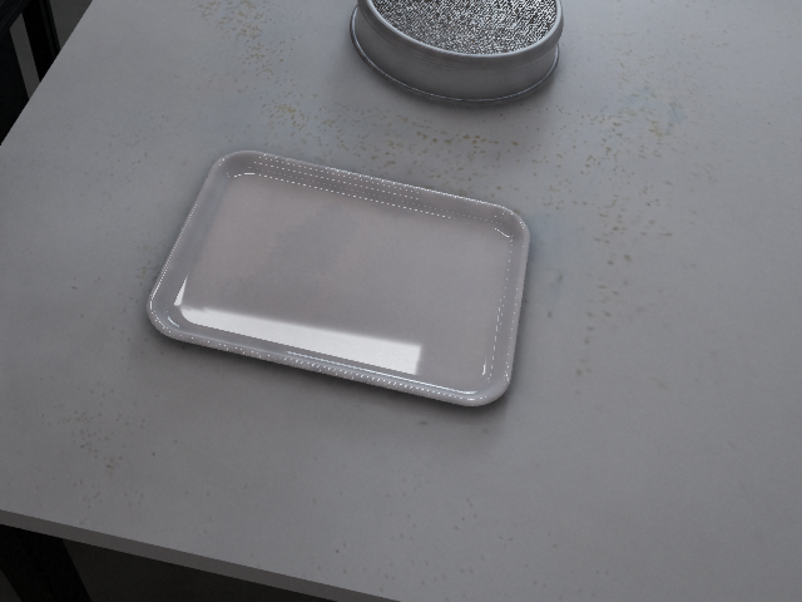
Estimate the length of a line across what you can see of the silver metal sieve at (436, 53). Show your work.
Real span ~ 18.9 cm
Edge pixels: (357, 53), (558, 53)
Span in the image = 558 - 357 = 201 px
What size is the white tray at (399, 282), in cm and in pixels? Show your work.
Real span ~ 26.3 cm
Edge pixels: (177, 235), (519, 314)
Span in the image = sqrt((519 - 177)**2 + (314 - 235)**2) = 351 px
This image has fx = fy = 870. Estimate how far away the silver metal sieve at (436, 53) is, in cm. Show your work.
Distance = focal length * real span / span in the image = 870 * 18.9 / 201 = 81.8 cm
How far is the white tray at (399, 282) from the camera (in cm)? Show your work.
Distance = focal length * real span / span in the image = 870 * 26.3 / 351 = 65.2 cm
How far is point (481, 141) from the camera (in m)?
0.77
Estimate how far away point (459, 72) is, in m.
0.78
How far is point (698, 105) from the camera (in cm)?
84.2
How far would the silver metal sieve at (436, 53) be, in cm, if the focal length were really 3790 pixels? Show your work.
Distance = focal length * real span / span in the image = 3790 * 18.9 / 201 = 356.4 cm
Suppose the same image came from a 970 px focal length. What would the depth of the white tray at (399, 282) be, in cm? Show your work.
Distance = focal length * real span / span in the image = 970 * 26.3 / 351 = 72.7 cm
